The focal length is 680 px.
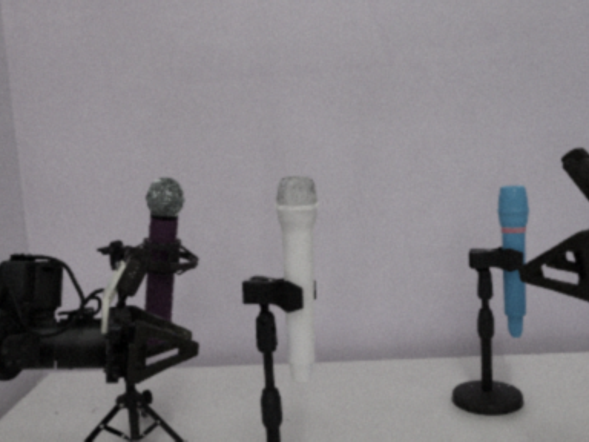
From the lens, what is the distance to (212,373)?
4.255 feet

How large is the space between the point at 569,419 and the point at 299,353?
1.635 ft

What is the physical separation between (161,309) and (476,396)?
0.516m

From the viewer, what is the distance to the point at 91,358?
29.90 inches

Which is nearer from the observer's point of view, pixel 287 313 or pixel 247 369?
pixel 287 313

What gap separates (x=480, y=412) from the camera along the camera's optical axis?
1.055 meters

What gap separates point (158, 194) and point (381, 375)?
574 millimetres

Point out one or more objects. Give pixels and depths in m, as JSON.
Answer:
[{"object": "blue microphone", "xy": [516, 214], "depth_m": 1.028}, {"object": "white microphone", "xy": [293, 206], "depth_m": 0.737}, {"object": "black tripod stand", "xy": [132, 401], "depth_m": 0.997}, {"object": "purple glitter microphone", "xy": [169, 204], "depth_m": 0.899}]

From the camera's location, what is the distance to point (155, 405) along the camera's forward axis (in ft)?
3.812

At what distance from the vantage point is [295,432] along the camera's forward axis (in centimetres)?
103.5

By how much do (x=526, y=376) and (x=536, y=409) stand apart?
13.3 centimetres

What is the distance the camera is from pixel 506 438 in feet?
3.211

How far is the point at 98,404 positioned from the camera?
118.2 cm

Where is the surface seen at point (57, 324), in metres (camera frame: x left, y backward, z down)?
(0.264, -0.759, 0.115)

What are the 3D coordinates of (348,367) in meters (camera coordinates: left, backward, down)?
(-0.102, -1.288, 0.275)

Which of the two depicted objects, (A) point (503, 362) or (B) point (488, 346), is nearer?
(B) point (488, 346)

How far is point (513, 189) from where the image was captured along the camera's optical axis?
40.49 inches

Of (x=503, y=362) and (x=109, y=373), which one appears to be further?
(x=503, y=362)
